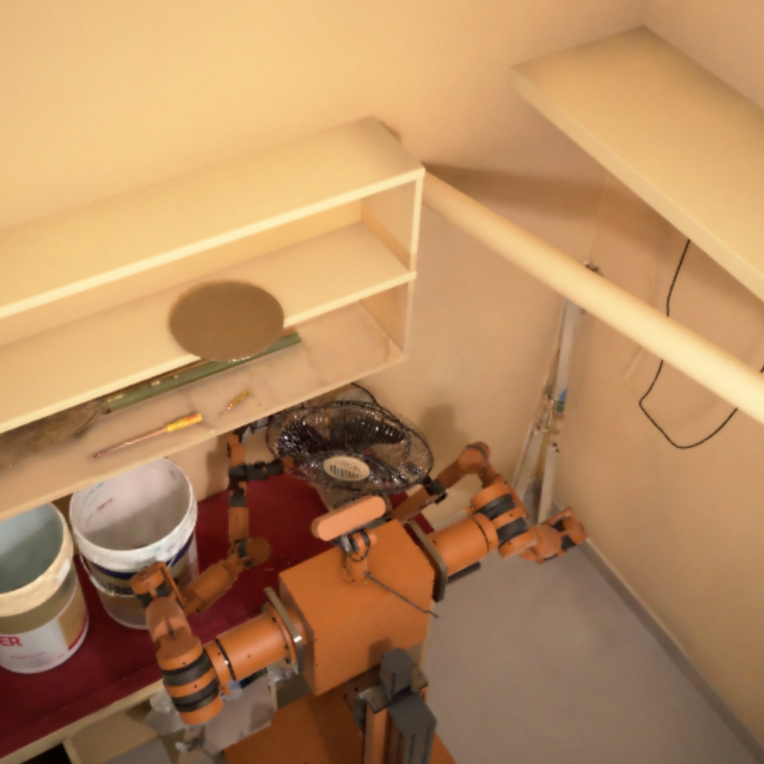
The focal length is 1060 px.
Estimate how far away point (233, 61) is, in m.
2.15
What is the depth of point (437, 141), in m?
2.60
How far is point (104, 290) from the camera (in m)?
2.38
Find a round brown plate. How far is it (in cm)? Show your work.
Pixel: (239, 326)
Edge pixels: (170, 321), (283, 321)
Size in pixels = 283 − 170 = 113 px
Real size ≈ 25.4 cm
Depth = focal length × real size / size in pixels = 1060 × 25.4 / 113 = 238.3 cm
